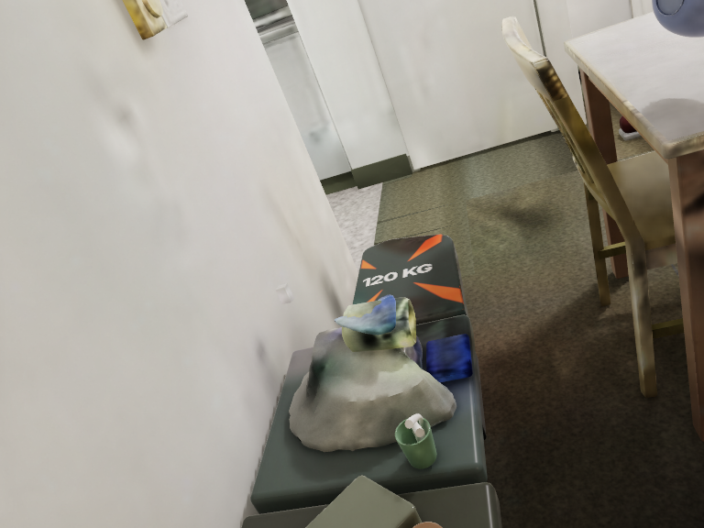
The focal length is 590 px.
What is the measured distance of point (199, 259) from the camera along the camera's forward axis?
1.139 metres

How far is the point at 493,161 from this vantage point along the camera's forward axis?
2.895 m

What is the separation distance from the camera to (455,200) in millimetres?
2700

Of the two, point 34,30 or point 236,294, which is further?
point 236,294

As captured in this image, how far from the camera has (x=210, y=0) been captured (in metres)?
1.492

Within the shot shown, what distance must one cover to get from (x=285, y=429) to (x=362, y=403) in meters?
0.221

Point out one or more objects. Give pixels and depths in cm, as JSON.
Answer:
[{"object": "chair", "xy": [646, 216], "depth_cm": 131.6}, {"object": "blue towel", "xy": [453, 351], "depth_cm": 114.9}, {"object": "light blue cloth", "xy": [381, 319], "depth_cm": 106.8}, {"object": "green cup", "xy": [406, 439], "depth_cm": 98.5}, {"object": "yellow-green cylinder", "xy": [407, 313], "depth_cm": 107.6}]

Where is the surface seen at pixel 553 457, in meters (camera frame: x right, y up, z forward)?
(0.483, -0.465, 1.419)

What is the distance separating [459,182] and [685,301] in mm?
1745

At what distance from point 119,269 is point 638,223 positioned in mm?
1071

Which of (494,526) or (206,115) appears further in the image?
(206,115)

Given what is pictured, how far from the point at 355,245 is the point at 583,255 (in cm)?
101.2

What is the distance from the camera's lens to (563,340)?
1.729m

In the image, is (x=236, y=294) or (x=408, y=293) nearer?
(x=236, y=294)

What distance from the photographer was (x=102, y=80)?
0.981m

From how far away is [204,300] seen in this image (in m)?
1.123

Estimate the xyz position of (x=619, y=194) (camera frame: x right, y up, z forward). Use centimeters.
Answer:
(54.0, 14.0, 119.5)

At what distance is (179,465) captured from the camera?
36.69 inches
